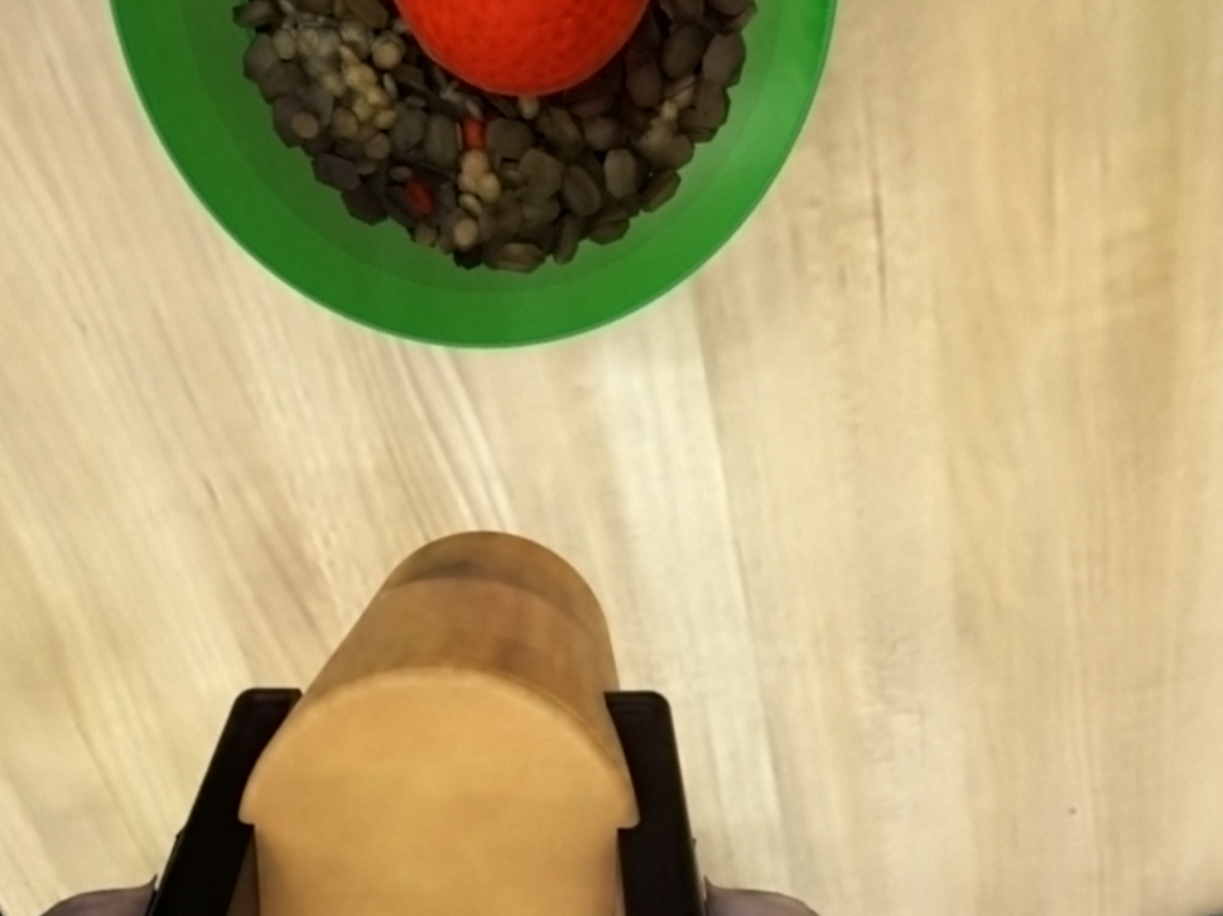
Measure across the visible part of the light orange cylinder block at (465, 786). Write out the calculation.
Real span ≈ 3.6 cm
Endpoints: (241, 820), (625, 763)
Span in pixels = √((625 − 241)² + (820 − 763)²) = 388 px
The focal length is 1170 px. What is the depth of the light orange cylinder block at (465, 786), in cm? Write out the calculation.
Distance = focal length × real span ÷ span in pixels = 1170 × 3.6 ÷ 388 = 10.9 cm
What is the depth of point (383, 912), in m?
0.110
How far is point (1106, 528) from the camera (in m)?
0.289
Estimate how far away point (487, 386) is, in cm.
27.4
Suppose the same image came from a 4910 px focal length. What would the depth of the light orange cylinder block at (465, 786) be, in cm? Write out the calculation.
Distance = focal length × real span ÷ span in pixels = 4910 × 3.6 ÷ 388 = 45.6 cm
